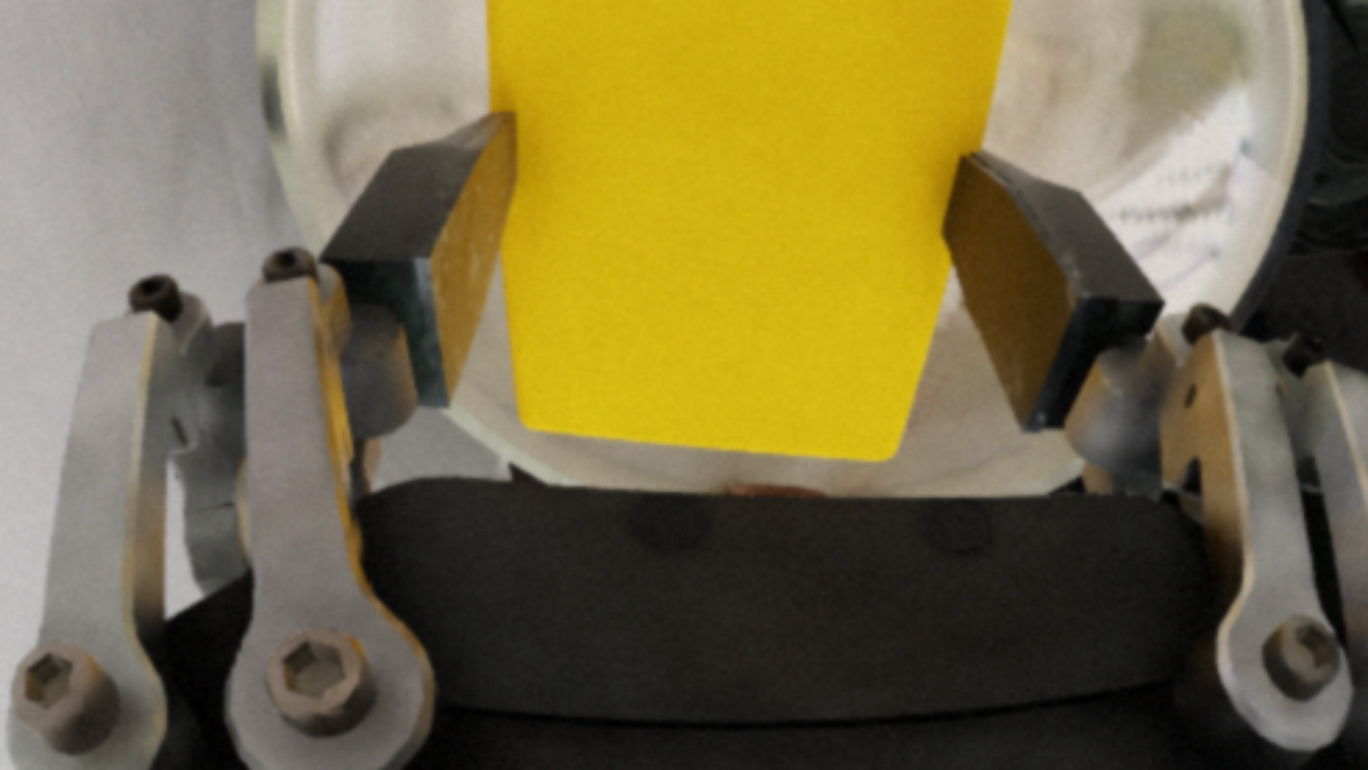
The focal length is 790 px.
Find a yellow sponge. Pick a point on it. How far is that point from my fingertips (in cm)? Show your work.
Where the fingertips would meet: at (729, 122), depth ≈ 13.4 cm
Yellow sponge: at (785, 279), depth ≈ 12.9 cm
Ahead = object depth - fingertip depth = 12.9 - 13.4 = -0.5 cm
Right of the fingertips ≈ 0.9 cm
Down from the fingertips ≈ 2.7 cm
Total distance = √(ahead² + right² + down²) = √((-0.5)² + 0.9² + 2.7²) = 2.9 cm
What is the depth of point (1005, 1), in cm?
9.9
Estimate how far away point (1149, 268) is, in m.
0.155
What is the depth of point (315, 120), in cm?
15.9
